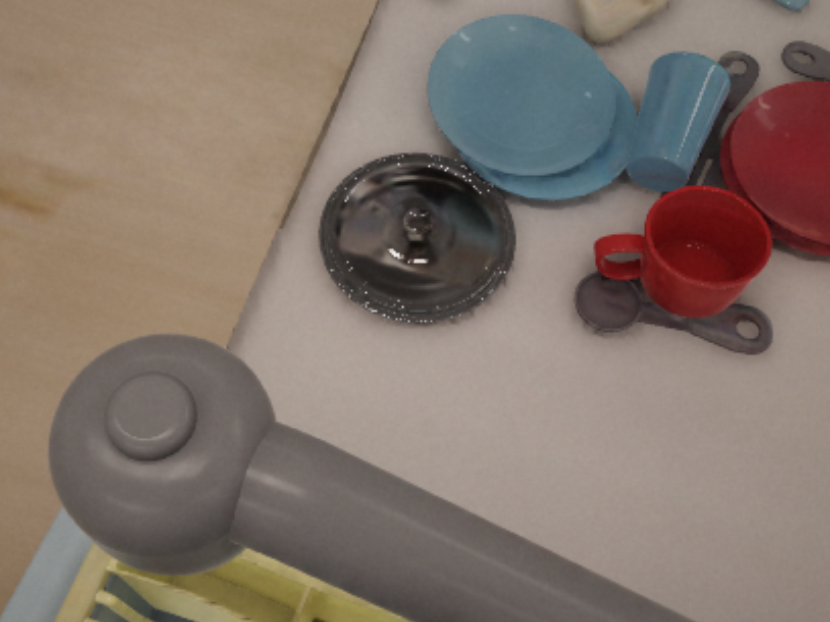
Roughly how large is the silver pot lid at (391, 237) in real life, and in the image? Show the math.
Actual span ≈ 9.7 cm
Edges: (318, 237), (515, 237)
Span in pixels = 515 - 318 = 197 px
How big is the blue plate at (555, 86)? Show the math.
Actual span ≈ 9.9 cm
Edges: (428, 95), (615, 95)
Span in pixels = 615 - 428 = 187 px
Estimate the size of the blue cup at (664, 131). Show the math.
Actual span ≈ 7.0 cm
Edges: (640, 185), (700, 55)
Span in pixels = √((700 - 640)² + (185 - 55)²) = 143 px
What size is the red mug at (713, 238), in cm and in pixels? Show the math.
Actual span ≈ 6.1 cm
Edges: (642, 287), (756, 210)
Span in pixels = √((756 - 642)² + (287 - 210)²) = 138 px
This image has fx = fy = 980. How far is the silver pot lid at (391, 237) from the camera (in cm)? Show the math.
Distance = focal length · actual span / span in pixels = 980 · 9.7 / 197 = 48.3 cm
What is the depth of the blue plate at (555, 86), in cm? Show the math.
Distance = focal length · actual span / span in pixels = 980 · 9.9 / 187 = 51.9 cm
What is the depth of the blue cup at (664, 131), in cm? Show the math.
Distance = focal length · actual span / span in pixels = 980 · 7.0 / 143 = 48.0 cm
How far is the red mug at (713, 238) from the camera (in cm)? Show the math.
Distance = focal length · actual span / span in pixels = 980 · 6.1 / 138 = 43.3 cm
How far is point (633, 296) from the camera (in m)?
0.469
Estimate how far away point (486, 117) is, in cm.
51.2
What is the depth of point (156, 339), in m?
0.139
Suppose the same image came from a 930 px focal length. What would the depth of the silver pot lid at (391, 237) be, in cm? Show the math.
Distance = focal length · actual span / span in pixels = 930 · 9.7 / 197 = 45.8 cm
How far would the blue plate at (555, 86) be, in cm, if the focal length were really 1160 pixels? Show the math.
Distance = focal length · actual span / span in pixels = 1160 · 9.9 / 187 = 61.4 cm
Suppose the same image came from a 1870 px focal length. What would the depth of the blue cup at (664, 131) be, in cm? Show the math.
Distance = focal length · actual span / span in pixels = 1870 · 7.0 / 143 = 91.5 cm
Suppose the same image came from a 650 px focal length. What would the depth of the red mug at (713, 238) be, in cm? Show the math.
Distance = focal length · actual span / span in pixels = 650 · 6.1 / 138 = 28.7 cm
